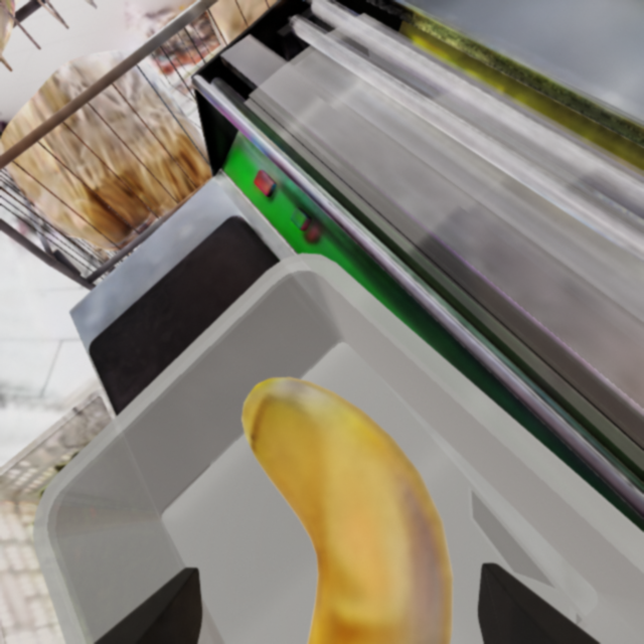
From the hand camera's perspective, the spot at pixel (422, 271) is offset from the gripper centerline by 5.6 centimetres up.
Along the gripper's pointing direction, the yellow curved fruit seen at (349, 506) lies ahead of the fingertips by 6.0 centimetres.
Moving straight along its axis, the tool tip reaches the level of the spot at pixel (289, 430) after 8.2 centimetres.
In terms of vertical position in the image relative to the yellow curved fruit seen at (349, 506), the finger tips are further down.
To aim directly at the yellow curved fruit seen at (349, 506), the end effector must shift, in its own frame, down.
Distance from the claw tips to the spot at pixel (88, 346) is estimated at 26.0 centimetres.
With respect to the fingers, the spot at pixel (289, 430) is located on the left.
